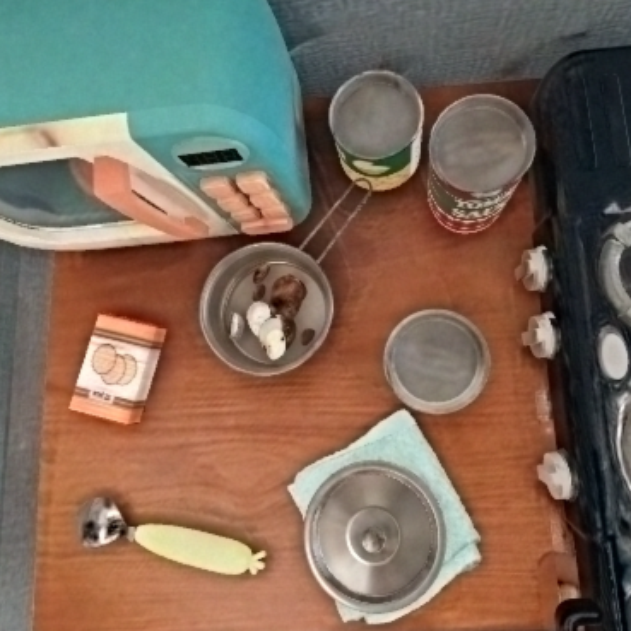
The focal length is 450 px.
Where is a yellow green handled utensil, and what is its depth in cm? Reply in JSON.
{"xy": [214, 549], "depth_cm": 30.5}
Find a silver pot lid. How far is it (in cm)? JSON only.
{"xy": [385, 518], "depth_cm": 31.1}
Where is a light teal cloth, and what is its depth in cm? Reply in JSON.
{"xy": [402, 435], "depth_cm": 32.2}
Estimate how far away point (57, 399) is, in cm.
34.7
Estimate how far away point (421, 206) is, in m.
0.354
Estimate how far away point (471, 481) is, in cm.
32.2
